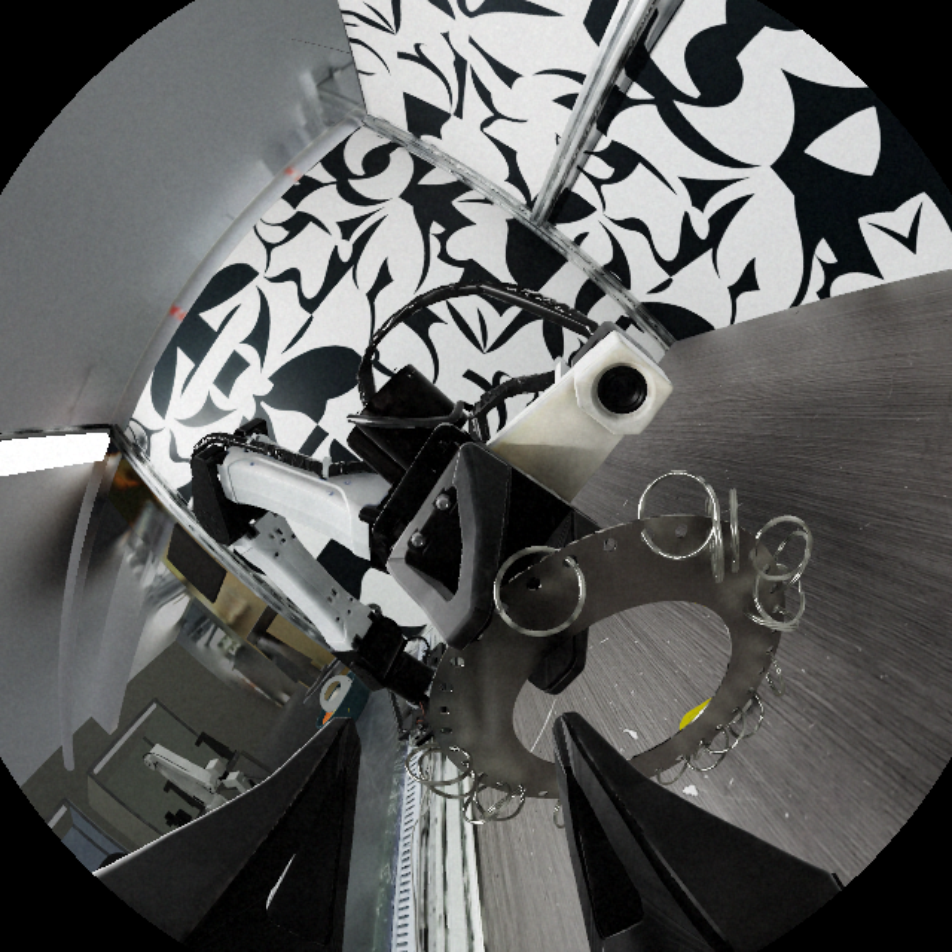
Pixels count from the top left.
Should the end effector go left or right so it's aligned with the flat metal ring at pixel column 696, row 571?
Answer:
right
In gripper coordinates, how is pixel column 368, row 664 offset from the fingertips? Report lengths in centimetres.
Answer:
11.8 left, 24.5 down, 29.6 forward
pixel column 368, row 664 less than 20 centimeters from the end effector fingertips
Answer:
No
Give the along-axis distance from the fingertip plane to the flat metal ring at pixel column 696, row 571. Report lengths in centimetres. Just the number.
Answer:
2.3
